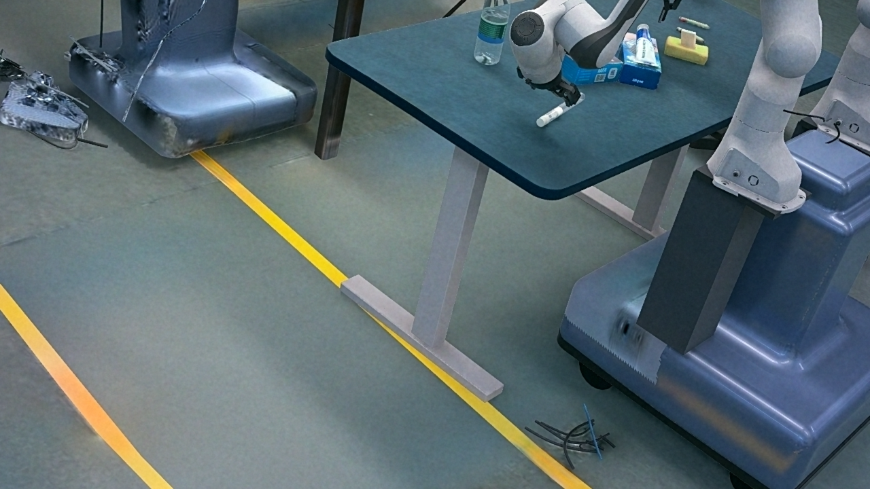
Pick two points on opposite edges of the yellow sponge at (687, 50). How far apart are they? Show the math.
Actual size ≈ 11.6 cm
Endpoints: (665, 44), (708, 56)
Apparent size = sqrt((708 - 665)^2 + (56 - 44)^2) = 45 px
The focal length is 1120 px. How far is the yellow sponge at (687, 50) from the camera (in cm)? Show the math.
Depth = focal length * actual size / apparent size = 1120 * 11.6 / 45 = 288.7 cm
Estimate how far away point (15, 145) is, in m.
3.382
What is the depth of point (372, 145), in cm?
380.7
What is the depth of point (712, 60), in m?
3.026
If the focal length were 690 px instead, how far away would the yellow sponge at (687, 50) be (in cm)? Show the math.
Depth = focal length * actual size / apparent size = 690 * 11.6 / 45 = 177.9 cm
